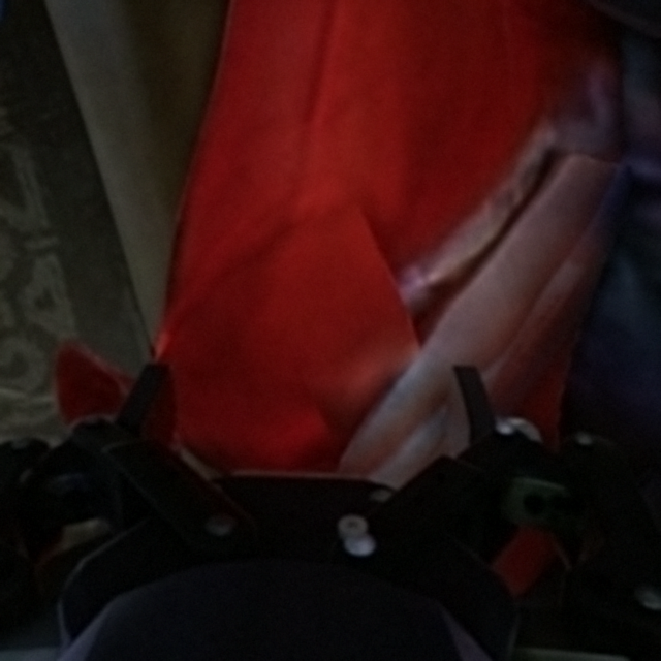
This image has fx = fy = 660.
In this photo, of pixel (24,445) and pixel (162,90), the more distant one is pixel (162,90).
Between pixel (341,57) and pixel (333,444), the greater distance from the camera belongs to pixel (333,444).
The range from the camera to pixel (278,444) is 247mm.
Relative to the camera, pixel (638,150) sits at a depth of 225mm.
Looking through the camera, pixel (395,565) is about 122mm away.
The distance separating pixel (341,57) and pixel (278,444) is roughly 135mm.
